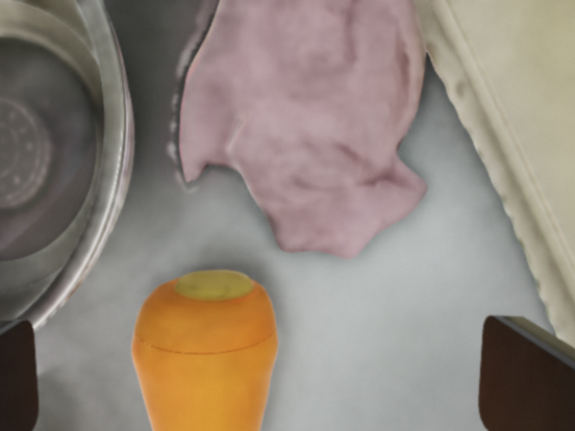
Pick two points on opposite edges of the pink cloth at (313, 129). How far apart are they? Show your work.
Real size ≈ 12.7 cm
Edges: (180, 129), (408, 129)
Size in pixels = 408 - 180 = 228 px
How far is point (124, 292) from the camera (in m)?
0.333
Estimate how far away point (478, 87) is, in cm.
26.2
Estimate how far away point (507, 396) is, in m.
0.095
